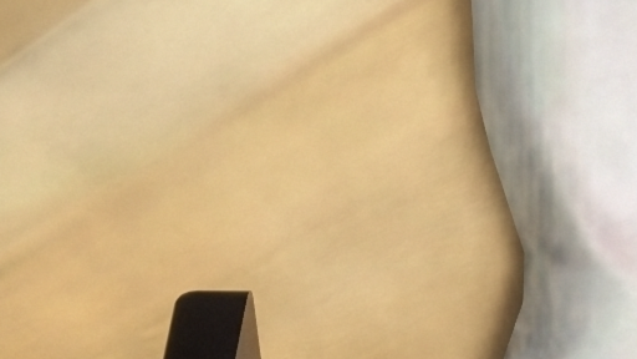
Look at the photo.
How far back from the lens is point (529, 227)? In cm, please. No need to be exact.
about 21 cm
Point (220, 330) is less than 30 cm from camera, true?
yes
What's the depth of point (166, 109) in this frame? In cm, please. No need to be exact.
about 20 cm
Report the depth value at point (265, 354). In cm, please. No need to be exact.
about 24 cm
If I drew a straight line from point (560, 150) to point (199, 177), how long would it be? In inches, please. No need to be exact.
about 2 in
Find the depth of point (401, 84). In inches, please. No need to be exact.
about 8 in
